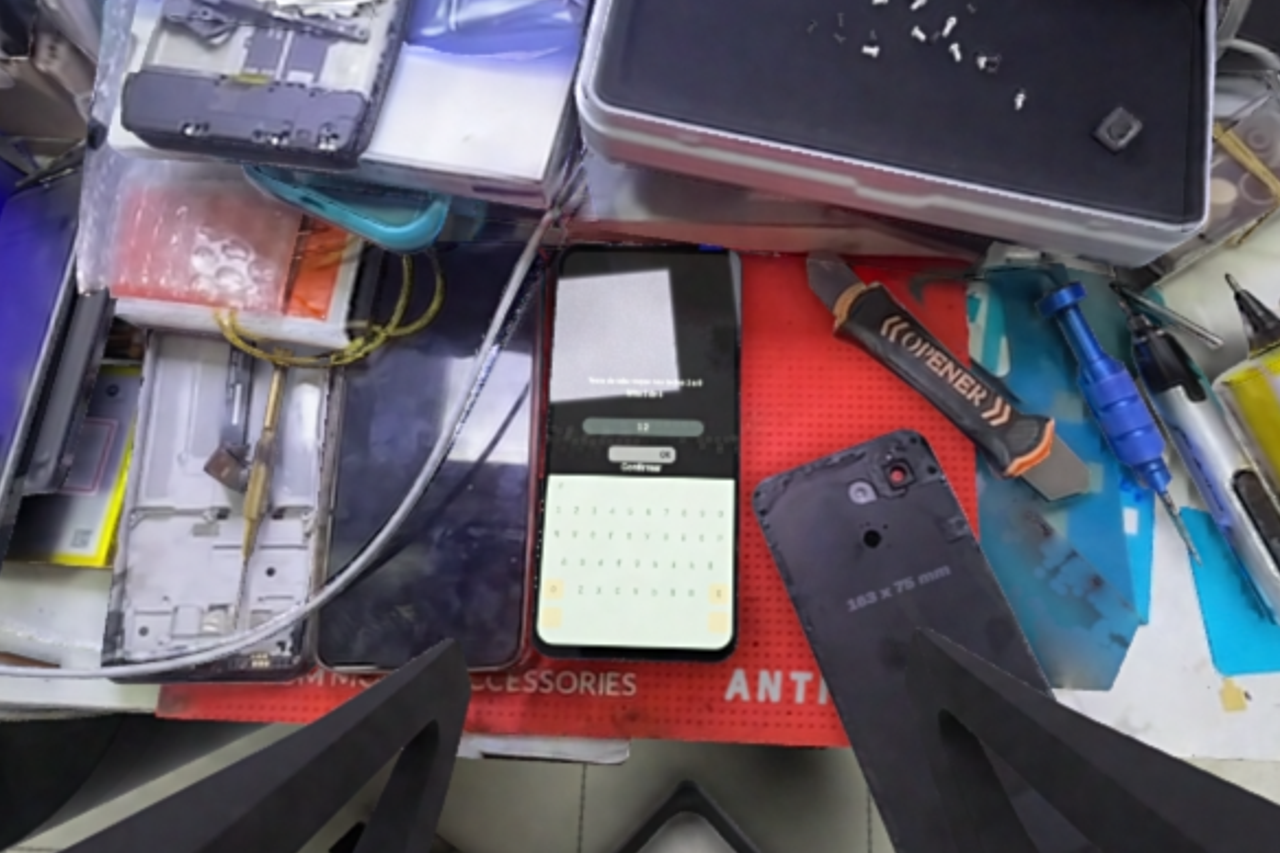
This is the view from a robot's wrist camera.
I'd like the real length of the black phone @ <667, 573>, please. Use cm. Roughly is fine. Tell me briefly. 16 cm end to end.
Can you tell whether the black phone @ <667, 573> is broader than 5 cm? Yes
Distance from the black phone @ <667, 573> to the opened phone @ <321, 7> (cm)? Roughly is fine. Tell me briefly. Just about 21 cm.
